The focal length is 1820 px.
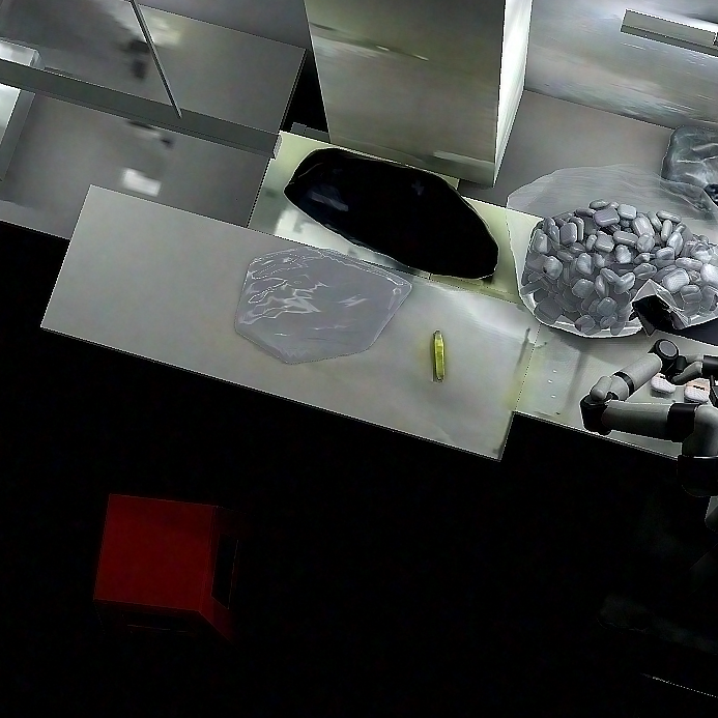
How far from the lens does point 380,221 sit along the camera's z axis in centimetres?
448.4

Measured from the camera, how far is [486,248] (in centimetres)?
445.8

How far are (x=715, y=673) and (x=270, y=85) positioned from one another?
2.012m

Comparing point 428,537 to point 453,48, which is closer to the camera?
point 453,48

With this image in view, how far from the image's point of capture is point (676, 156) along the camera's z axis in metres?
4.474

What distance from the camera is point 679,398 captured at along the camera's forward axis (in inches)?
174.35

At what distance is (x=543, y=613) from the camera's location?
5066mm

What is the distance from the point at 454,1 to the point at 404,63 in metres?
0.402

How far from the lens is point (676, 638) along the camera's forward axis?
4.846m

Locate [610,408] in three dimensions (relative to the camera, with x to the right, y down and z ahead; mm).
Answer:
(563, 111, 4057)

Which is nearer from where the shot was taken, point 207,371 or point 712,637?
point 207,371

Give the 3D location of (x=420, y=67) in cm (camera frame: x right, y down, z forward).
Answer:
(13.4, -63.6, 396.6)

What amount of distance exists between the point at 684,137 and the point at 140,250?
54.56 inches

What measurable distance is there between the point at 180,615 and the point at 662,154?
1.709 m

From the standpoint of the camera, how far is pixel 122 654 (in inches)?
200.75

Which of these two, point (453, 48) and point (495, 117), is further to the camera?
point (495, 117)

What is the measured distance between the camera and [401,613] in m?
5.086
